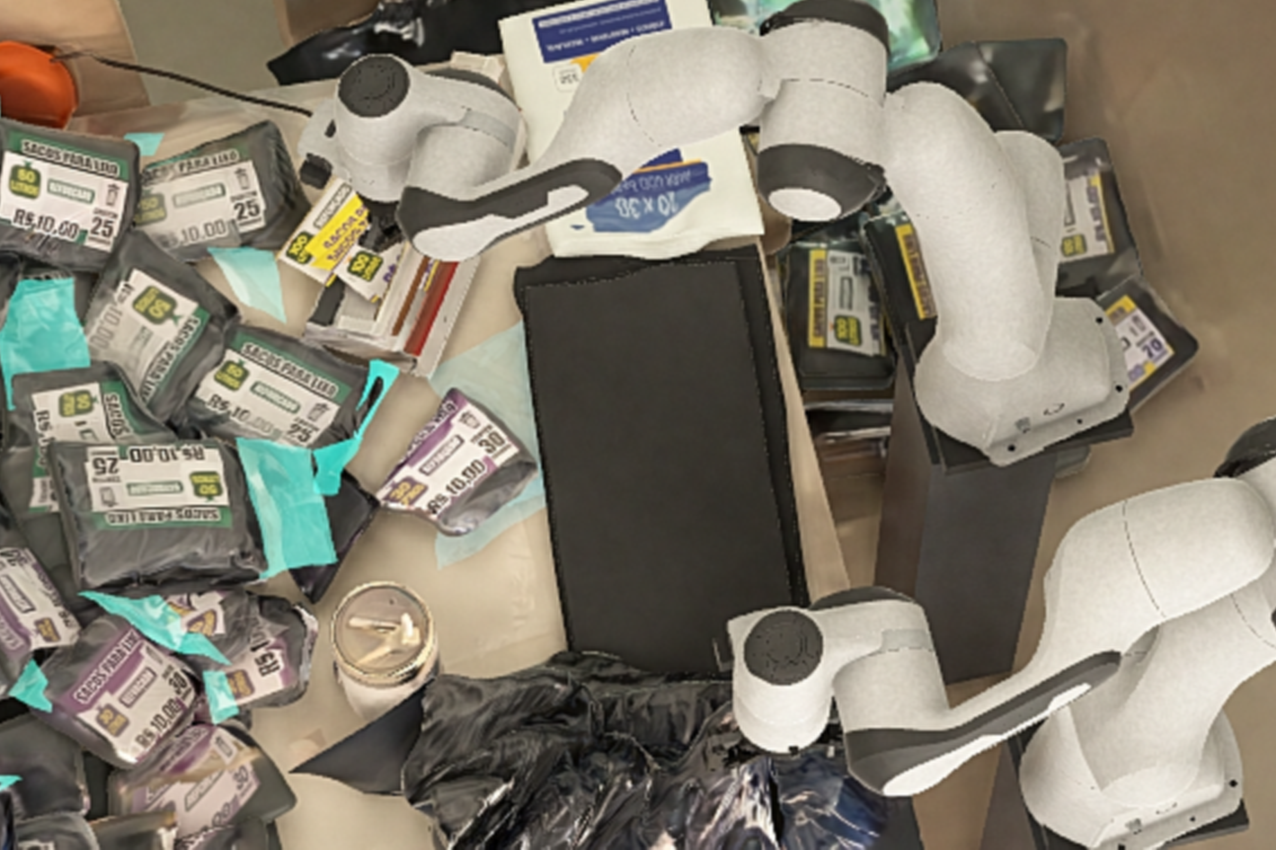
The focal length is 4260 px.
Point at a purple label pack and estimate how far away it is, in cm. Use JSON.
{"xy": [497, 470], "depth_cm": 443.2}
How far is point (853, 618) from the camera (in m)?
3.75
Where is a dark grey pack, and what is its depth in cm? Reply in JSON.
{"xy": [309, 397], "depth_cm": 447.3}
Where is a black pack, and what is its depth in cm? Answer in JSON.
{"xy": [851, 328], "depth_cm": 518.7}
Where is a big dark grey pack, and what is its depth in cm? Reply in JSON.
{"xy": [188, 490], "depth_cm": 436.1}
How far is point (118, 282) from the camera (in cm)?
449.4
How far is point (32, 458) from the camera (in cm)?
438.3
